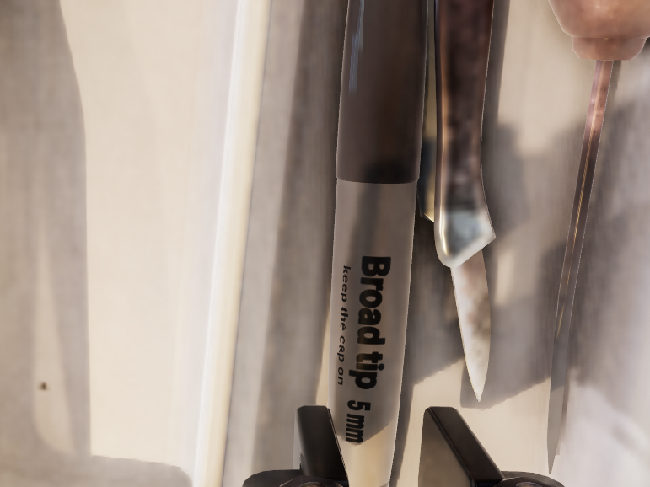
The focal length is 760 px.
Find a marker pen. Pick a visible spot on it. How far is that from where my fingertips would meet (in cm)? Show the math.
Where the fingertips would meet: at (372, 448), depth ~ 17.1 cm
Marker pen: at (357, 286), depth ~ 17.3 cm
Ahead = object depth - fingertip depth = 17.3 - 17.1 = 0.2 cm
Right of the fingertips ~ -0.3 cm
Down from the fingertips ~ -3.6 cm
Total distance = sqrt(ahead**2 + right**2 + down**2) = sqrt(0.2**2 + (-0.3)**2 + (-3.6)**2) = 3.6 cm
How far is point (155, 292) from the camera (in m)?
0.19
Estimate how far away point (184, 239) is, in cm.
18.8
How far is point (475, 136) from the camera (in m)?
0.17
